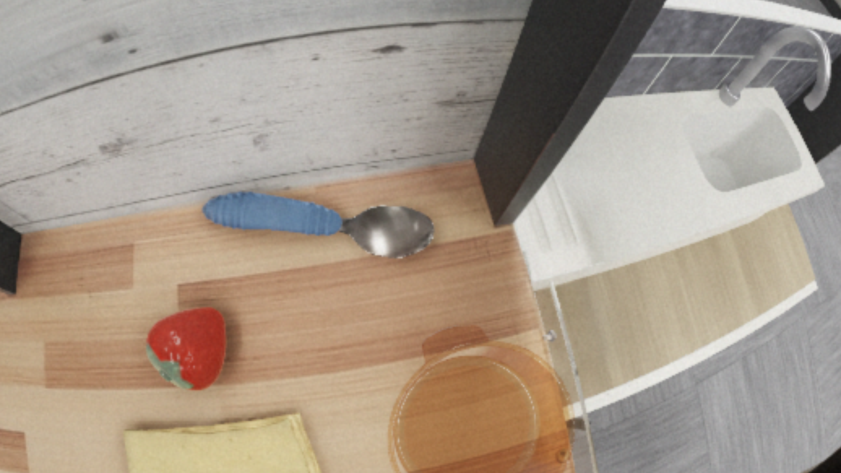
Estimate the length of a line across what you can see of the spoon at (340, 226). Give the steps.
Actual span ≈ 13.4 cm
Edge pixels: (203, 213), (433, 235)
Span in pixels = √((433 - 203)² + (235 - 213)²) = 231 px
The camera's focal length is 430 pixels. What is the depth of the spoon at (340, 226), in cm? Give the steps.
Distance = focal length · actual span / span in pixels = 430 · 13.4 / 231 = 24.9 cm
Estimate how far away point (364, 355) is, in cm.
21.7
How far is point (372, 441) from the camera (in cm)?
19.7
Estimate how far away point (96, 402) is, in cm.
19.6
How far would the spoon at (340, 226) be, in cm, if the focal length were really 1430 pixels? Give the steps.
Distance = focal length · actual span / span in pixels = 1430 · 13.4 / 231 = 83.0 cm
